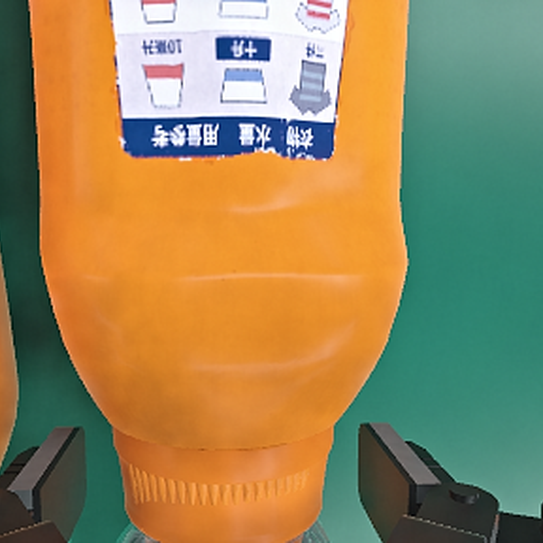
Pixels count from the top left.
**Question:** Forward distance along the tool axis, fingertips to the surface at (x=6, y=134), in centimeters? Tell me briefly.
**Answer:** 2.9 centimeters more.

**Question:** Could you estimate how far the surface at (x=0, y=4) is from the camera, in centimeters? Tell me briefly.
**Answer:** 16.6 centimeters from the camera.

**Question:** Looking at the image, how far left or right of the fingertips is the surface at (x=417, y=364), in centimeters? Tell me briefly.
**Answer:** 6.4 centimeters right or so.

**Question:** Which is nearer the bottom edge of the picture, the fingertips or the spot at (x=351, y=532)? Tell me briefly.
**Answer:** The spot at (x=351, y=532) is closer to the bottom edge than the fingertips.

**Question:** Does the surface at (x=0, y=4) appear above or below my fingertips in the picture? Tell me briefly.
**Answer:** In the picture, the surface at (x=0, y=4) is above the fingertips.

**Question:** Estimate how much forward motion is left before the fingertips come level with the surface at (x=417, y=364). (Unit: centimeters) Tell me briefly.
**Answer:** About 3.1 centimeters.

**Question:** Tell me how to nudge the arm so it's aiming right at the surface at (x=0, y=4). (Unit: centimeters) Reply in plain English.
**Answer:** 6.5 centimeters left and 12.7 centimeters up in the gripper's own frame.

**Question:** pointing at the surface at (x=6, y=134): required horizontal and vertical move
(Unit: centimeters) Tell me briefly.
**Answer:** Roughly 6.5 centimeters left and 8.9 centimeters up.

